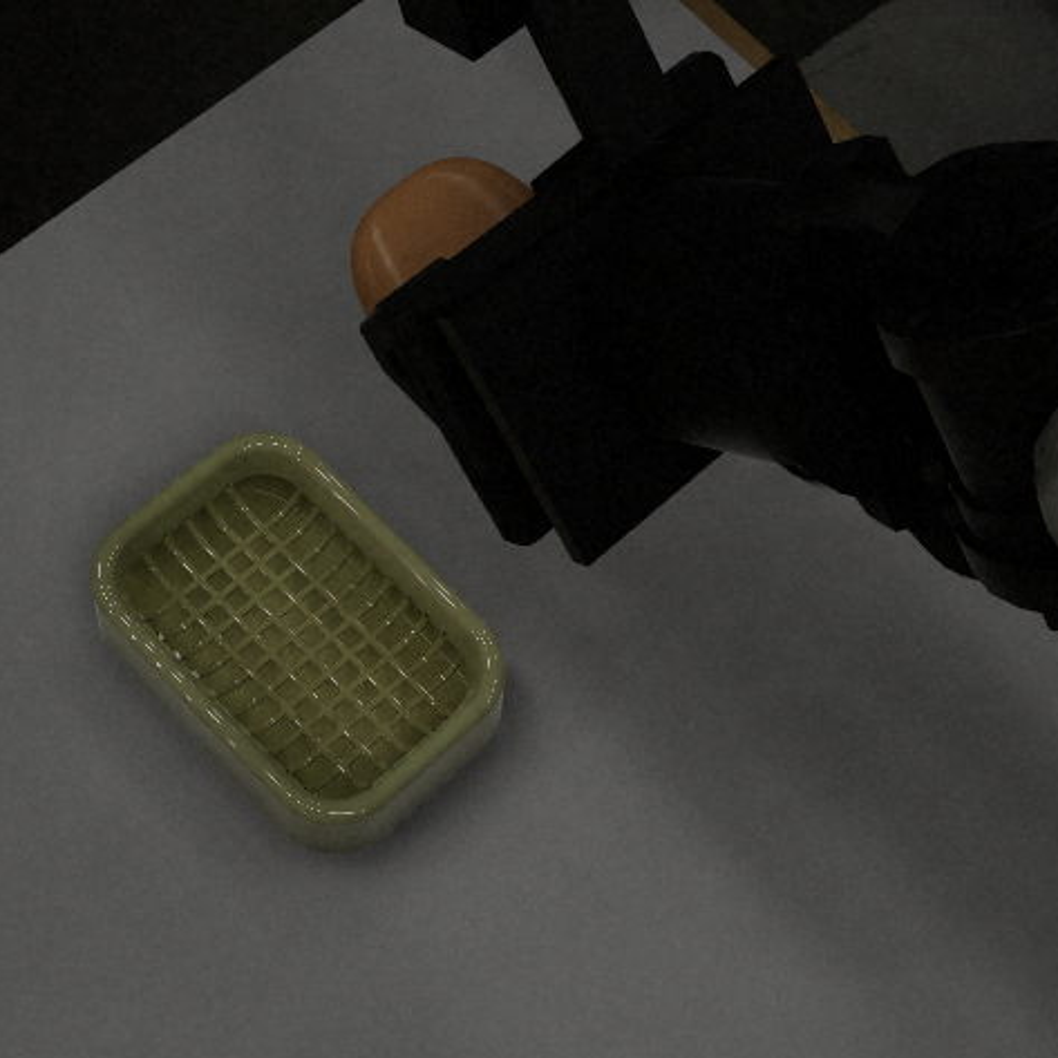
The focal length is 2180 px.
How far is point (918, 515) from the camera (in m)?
0.43
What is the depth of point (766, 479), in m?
0.74
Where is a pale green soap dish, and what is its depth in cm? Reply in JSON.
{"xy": [291, 674], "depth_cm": 68.4}
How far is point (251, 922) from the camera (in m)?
0.67
